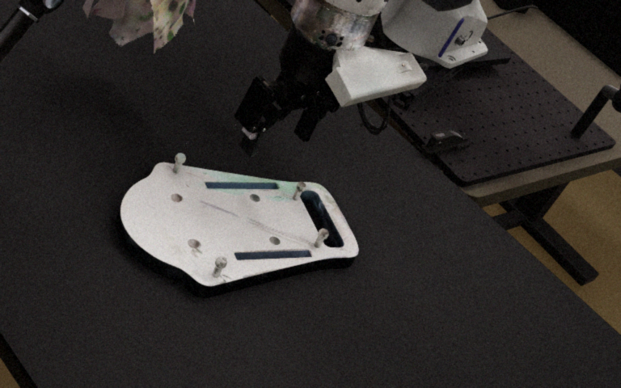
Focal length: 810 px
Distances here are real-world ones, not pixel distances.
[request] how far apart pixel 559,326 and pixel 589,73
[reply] around 88.0 centimetres
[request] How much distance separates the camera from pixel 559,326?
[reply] around 102.9 centimetres
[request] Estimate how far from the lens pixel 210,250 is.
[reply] around 86.8 centimetres
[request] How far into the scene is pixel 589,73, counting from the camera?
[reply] around 174.1 centimetres
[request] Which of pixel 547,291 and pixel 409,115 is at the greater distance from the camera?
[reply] pixel 409,115
